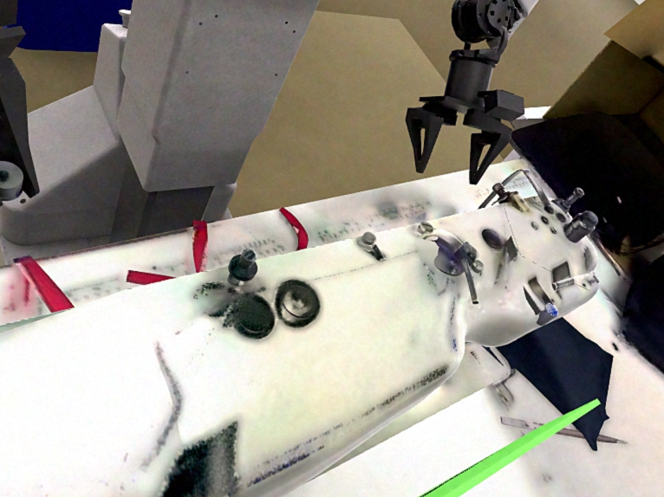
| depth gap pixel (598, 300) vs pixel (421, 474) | 34 cm |
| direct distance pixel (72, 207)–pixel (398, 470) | 85 cm |
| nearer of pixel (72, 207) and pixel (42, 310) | pixel (42, 310) |
